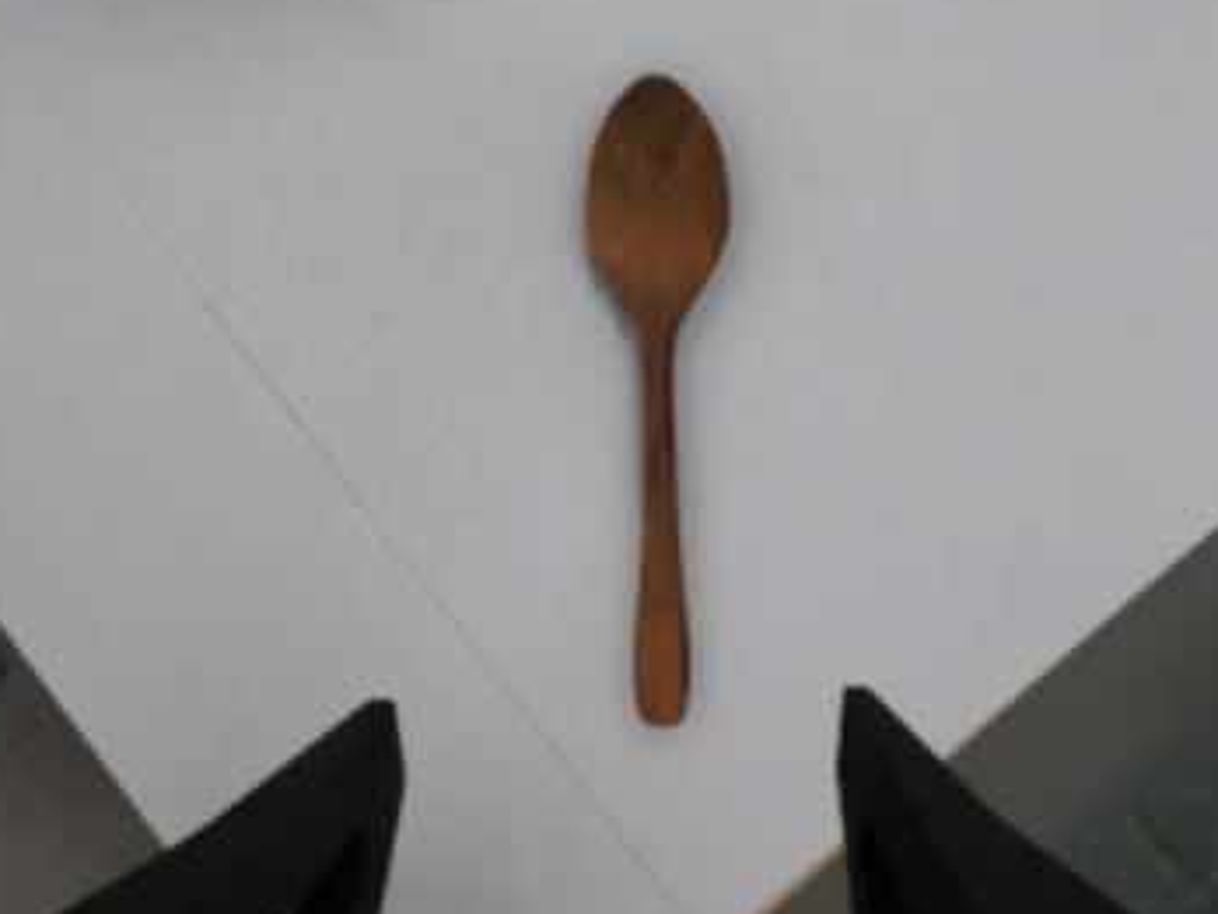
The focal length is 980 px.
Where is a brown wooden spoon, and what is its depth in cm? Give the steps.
Location: (642, 222)
Endpoints: (658, 73), (658, 728)
Apparent size = 728 - 73 = 655 px
Real size ~ 19.0 cm
Depth = focal length * real size / apparent size = 980 * 19.0 / 655 = 28.4 cm
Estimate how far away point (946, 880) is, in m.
0.078
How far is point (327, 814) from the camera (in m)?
0.099
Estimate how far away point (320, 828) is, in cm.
9.7
